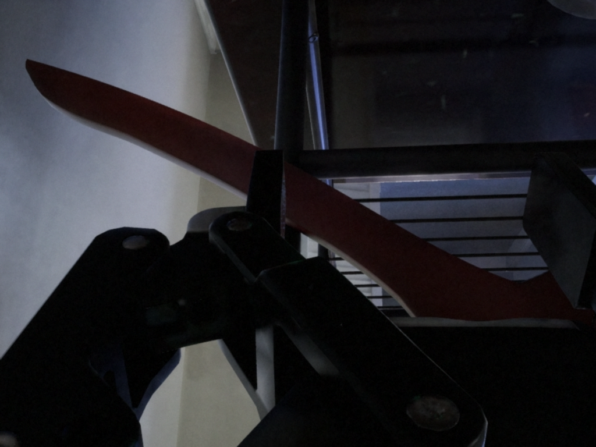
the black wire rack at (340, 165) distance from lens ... 29 centimeters
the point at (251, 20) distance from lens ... 42 centimeters
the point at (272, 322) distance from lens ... 10 centimeters
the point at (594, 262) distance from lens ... 13 centimeters
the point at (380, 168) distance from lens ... 29 centimeters
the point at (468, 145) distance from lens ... 29 centimeters
